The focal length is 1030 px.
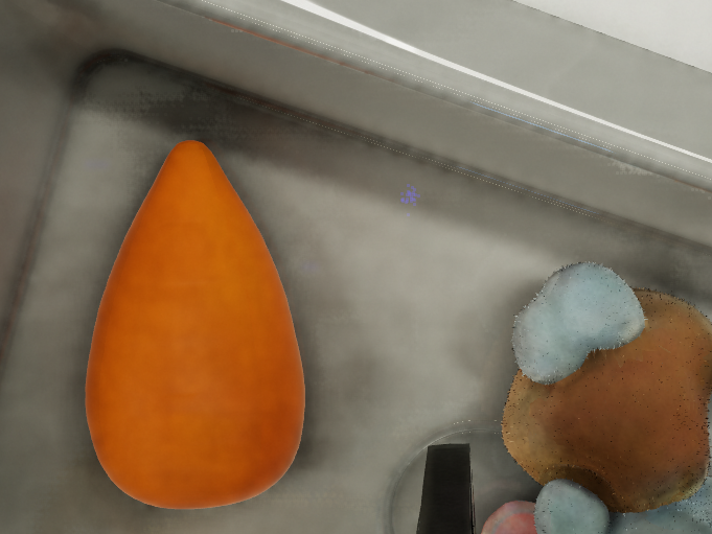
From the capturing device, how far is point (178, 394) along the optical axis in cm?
18.2

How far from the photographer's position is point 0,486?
214 mm

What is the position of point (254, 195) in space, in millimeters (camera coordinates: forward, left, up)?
(209, 20, 14)

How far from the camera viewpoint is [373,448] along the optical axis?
217mm

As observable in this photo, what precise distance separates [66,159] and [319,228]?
0.167 ft

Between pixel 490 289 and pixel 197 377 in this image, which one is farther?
pixel 490 289

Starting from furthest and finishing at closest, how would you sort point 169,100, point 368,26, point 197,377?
point 169,100 > point 197,377 > point 368,26

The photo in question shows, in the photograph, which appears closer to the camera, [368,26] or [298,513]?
[368,26]

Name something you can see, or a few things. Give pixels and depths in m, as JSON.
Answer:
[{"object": "orange carrot toy", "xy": [220, 360], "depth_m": 0.184}]

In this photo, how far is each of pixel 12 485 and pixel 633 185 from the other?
0.138 meters

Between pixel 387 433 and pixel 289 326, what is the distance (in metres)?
0.036

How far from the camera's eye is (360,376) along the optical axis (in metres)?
0.215

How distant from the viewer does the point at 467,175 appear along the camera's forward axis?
0.688 ft

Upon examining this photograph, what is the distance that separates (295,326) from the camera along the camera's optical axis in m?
0.213

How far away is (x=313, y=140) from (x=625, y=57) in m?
0.080

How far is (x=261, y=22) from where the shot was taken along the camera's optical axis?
0.140 metres

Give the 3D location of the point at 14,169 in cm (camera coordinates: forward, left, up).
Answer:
(19.1, 6.1, 1.7)

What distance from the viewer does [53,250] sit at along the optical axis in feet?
0.686
